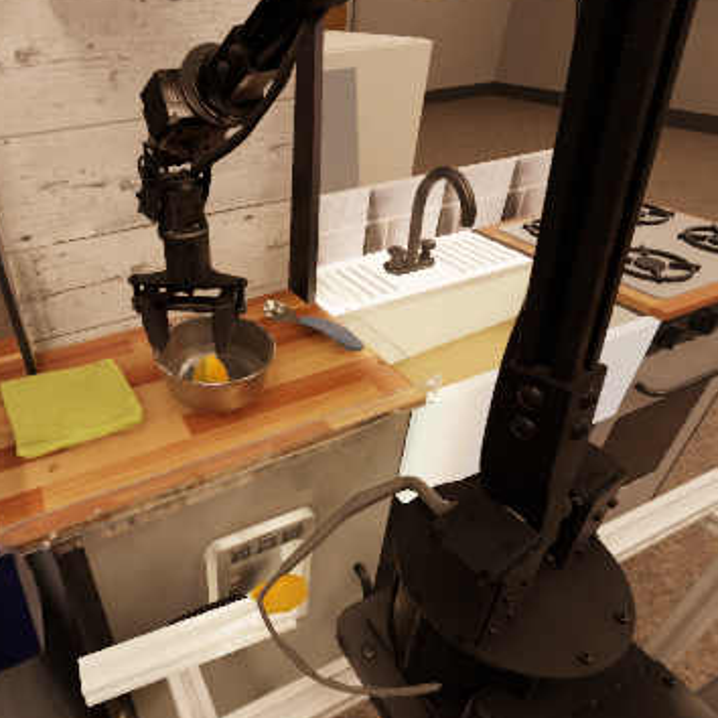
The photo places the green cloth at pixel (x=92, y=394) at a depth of 17.8 inches.
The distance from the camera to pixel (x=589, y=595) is 10.7 inches.
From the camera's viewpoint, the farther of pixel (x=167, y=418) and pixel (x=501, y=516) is pixel (x=167, y=418).
